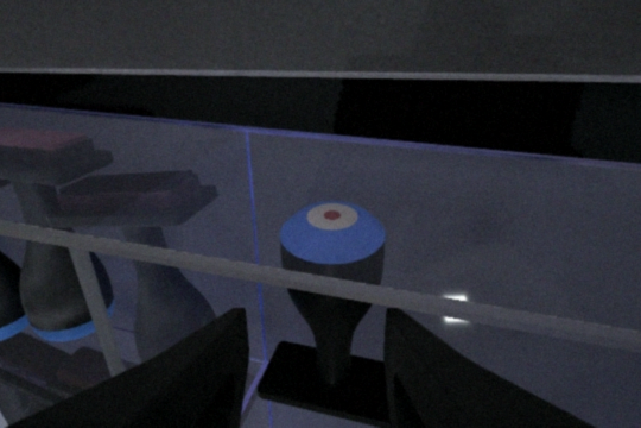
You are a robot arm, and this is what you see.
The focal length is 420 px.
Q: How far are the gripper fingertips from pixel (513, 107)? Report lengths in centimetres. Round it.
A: 6
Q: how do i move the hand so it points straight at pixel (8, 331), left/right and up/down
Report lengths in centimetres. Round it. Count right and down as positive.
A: -10, +2
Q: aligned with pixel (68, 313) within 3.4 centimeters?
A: No
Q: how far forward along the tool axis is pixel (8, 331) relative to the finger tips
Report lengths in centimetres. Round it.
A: 3
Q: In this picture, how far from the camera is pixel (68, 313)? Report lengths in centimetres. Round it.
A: 12
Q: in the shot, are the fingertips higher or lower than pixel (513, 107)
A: Lower
